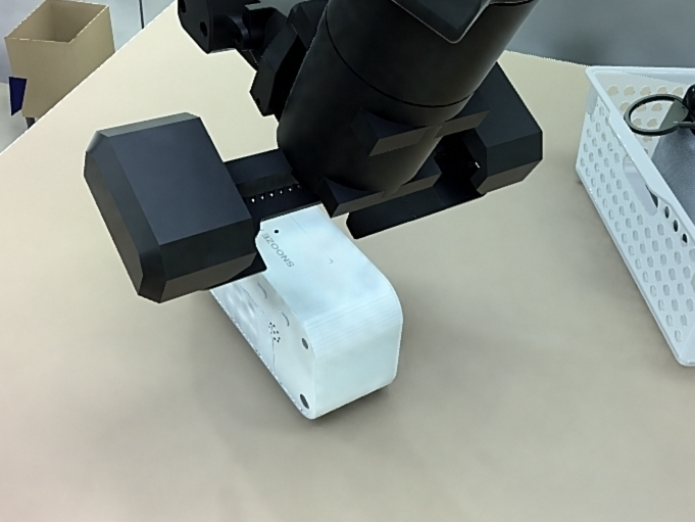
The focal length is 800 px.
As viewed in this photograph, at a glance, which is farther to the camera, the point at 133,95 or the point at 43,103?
the point at 43,103

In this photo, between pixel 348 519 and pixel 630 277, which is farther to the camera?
pixel 630 277

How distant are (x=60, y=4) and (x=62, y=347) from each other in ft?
5.880

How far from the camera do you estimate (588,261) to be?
493 millimetres

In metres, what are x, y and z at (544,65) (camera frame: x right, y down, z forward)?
(0.173, -0.171, 0.690)

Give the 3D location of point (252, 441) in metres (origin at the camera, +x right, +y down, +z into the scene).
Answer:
(-0.044, 0.084, 0.381)

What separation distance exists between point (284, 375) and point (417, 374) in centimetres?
7.0

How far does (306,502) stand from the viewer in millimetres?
358

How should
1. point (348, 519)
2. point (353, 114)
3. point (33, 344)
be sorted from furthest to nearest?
point (33, 344) → point (348, 519) → point (353, 114)

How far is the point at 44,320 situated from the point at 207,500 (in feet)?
0.471

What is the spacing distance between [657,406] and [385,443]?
0.145m

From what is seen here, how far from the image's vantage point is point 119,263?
469mm

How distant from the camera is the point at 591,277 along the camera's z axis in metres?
0.481

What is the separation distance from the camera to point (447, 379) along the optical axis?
0.415m

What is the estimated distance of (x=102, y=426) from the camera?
0.384 metres

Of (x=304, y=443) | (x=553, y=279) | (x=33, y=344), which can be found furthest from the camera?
(x=553, y=279)

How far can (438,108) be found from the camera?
0.836 feet

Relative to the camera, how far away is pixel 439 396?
1.331 feet

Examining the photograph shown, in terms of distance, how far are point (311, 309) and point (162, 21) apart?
1.462ft

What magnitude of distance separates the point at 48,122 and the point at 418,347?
320 mm

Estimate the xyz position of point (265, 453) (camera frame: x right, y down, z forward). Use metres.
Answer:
(-0.037, 0.089, 0.376)

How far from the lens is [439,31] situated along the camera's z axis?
7.79 inches

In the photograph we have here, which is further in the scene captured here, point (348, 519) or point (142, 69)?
point (142, 69)
